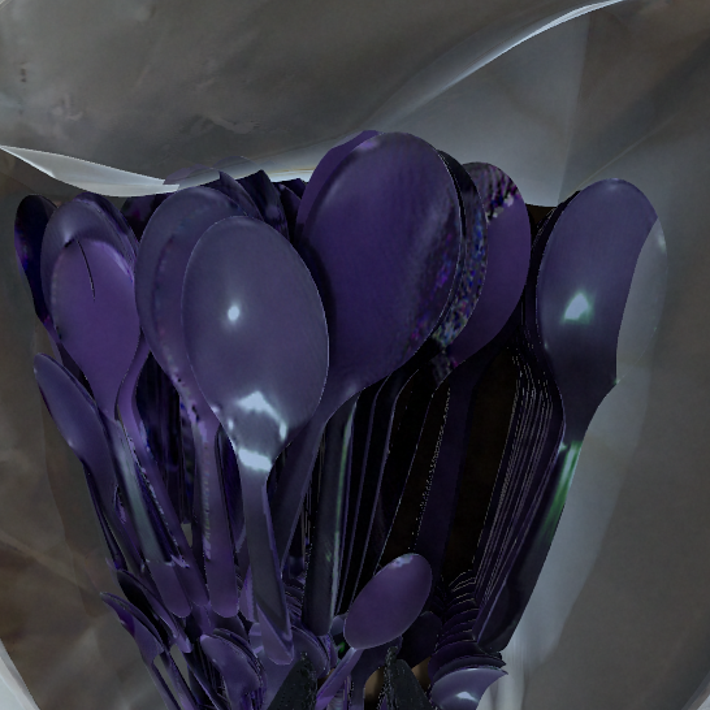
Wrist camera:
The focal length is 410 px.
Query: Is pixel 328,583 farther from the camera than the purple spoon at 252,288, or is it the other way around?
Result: Pixel 328,583.
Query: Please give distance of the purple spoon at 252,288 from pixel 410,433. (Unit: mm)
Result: Around 58mm.
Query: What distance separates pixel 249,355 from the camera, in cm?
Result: Around 8.8cm.
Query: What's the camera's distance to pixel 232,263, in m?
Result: Around 0.075m.
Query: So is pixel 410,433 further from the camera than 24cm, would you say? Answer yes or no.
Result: No.
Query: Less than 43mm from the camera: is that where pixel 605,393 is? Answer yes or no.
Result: No.
